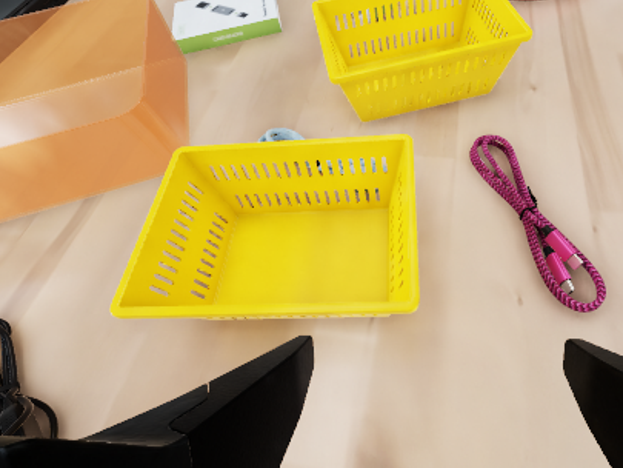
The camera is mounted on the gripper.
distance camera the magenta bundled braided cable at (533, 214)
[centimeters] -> Around 20.5cm.
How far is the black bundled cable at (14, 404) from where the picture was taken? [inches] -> Estimated at 9.4in.
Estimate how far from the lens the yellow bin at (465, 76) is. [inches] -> About 10.3in.
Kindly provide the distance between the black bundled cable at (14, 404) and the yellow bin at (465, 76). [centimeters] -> approx 35.9cm
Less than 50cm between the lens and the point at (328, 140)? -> Yes
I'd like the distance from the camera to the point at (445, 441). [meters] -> Its depth is about 0.171m.
